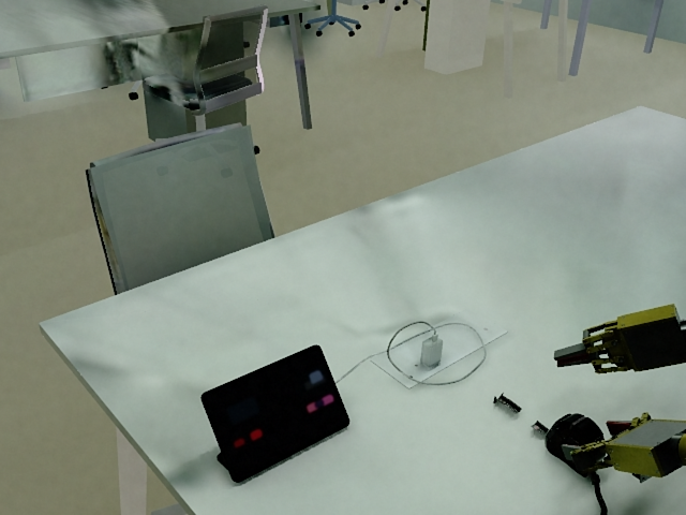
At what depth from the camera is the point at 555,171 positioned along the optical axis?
2234mm

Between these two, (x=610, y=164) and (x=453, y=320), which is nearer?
(x=453, y=320)

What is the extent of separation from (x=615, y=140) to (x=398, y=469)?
173.4 cm

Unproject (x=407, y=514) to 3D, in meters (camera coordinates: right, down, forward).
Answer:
(0.097, 0.385, 1.088)

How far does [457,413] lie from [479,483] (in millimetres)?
159

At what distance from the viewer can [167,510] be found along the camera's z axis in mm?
1896

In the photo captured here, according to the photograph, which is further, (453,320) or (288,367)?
(453,320)

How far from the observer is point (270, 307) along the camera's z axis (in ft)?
5.08

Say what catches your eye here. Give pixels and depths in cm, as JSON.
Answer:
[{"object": "black tablet", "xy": [262, 432], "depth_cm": 116.1}, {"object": "white charger", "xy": [429, 352], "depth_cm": 136.6}]

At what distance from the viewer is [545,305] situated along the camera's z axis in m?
1.59

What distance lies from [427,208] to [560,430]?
0.92m

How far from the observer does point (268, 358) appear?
55.04 inches

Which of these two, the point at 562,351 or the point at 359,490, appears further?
the point at 562,351

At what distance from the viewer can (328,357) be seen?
1407 millimetres

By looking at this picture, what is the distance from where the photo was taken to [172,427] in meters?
1.23

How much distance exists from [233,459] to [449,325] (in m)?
0.57

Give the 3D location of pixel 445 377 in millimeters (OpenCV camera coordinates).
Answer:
(193, 225, 1367)

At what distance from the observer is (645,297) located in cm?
162.7
